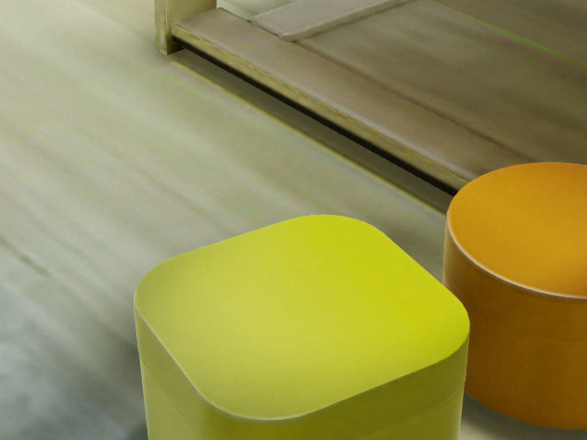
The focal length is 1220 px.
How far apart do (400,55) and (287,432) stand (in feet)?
0.659

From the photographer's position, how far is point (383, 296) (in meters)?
0.232

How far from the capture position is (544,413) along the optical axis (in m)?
0.253

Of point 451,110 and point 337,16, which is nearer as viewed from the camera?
point 451,110

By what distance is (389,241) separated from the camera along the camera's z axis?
0.248m

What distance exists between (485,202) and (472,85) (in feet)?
0.356

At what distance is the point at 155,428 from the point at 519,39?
0.207 metres

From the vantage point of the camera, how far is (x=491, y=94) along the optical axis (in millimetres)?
361

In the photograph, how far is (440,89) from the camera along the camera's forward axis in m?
0.363

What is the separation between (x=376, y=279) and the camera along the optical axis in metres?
0.237

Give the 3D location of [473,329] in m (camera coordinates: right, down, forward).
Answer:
(0.037, 0.023, 0.254)

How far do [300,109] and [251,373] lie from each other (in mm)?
161

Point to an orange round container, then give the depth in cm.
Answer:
[536, 377], 24.9 cm

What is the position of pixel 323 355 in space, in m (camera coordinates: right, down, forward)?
(0.005, 0.024, 0.218)

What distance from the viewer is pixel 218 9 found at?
412mm

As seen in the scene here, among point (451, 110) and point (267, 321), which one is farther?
point (451, 110)

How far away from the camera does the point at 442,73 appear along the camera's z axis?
14.65 inches

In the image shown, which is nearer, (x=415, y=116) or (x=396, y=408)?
(x=396, y=408)
